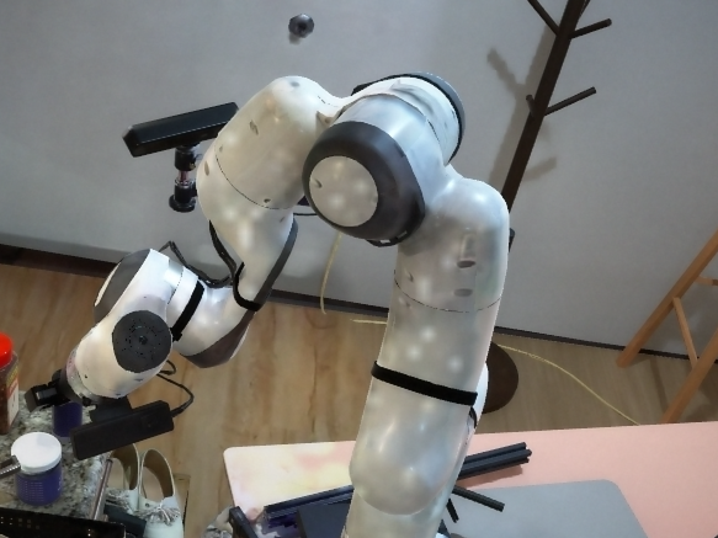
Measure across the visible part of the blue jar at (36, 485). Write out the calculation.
Physical size ≈ 6.6 cm
Edge pixels: (15, 492), (62, 479)
Size in the image = √((62 - 15)² + (492 - 479)²) = 49 px
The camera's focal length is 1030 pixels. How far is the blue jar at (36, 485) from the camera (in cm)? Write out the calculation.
Distance from the camera = focal length × physical size / size in the image = 1030 × 6.6 / 49 = 138.7 cm
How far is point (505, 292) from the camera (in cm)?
315.9
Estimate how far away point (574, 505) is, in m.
1.610
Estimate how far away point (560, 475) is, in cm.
168.1
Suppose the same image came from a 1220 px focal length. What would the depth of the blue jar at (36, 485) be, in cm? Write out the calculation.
Distance from the camera = focal length × physical size / size in the image = 1220 × 6.6 / 49 = 164.3 cm
